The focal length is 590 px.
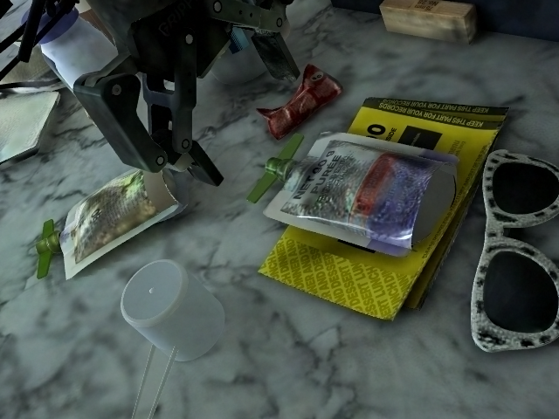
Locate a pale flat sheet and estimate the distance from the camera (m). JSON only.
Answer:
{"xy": [14, 127], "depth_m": 0.610}

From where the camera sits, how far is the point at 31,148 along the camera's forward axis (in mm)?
600

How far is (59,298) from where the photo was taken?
1.464 feet

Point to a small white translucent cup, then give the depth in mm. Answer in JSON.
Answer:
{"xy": [178, 310], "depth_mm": 333}

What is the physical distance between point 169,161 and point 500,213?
0.598 feet

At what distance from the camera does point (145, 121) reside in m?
0.482

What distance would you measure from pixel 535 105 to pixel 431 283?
0.141 m

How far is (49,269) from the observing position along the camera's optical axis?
47.2cm

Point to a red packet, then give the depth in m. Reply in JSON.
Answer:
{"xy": [326, 90], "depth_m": 0.459}

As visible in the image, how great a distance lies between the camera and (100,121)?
12.22 inches

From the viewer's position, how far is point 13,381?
0.413m

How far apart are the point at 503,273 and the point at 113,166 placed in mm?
349

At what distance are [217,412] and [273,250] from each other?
0.351ft

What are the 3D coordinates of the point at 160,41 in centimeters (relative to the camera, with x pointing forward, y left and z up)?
(30.8, 6.2, 8.7)

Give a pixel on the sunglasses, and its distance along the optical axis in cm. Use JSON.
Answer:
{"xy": [507, 302], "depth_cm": 29.0}

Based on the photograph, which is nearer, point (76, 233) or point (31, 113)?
point (76, 233)

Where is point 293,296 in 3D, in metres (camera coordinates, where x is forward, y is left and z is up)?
(0.362, -0.008, -0.053)

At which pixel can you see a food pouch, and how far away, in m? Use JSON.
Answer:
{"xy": [330, 201], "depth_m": 0.367}

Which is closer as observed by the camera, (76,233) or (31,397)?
(31,397)

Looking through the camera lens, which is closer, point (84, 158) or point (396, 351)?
point (396, 351)

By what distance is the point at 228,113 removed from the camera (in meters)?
0.501

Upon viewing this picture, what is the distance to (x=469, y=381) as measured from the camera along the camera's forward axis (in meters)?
0.290
